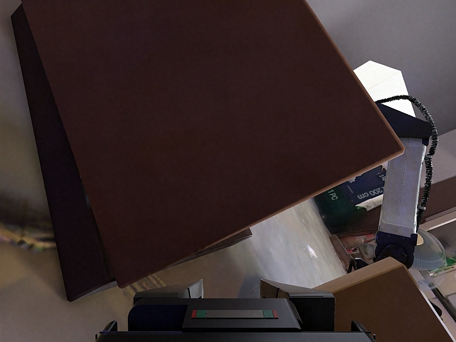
claw alignment to the spot at (103,46) = left 94 millimeters, up 177 millimeters
end effector proximity winner the spot at (53,244) vs the spot at (245,244) = the spot at (53,244)
the spot at (103,46) distance from viewpoint = 187 millimeters
